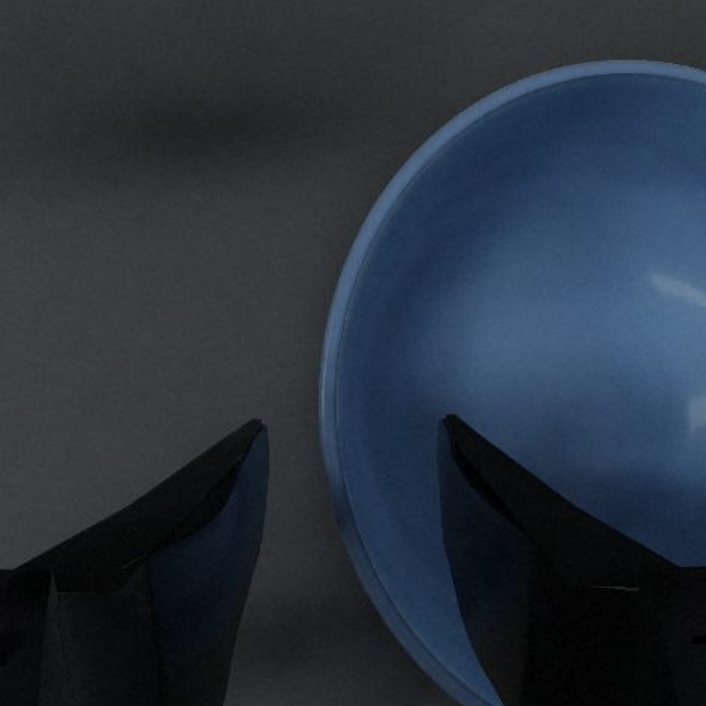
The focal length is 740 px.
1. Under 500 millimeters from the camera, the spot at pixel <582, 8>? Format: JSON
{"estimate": true}
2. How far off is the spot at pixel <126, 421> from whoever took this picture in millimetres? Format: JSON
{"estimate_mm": 176}
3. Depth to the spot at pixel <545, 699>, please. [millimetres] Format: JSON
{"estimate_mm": 84}
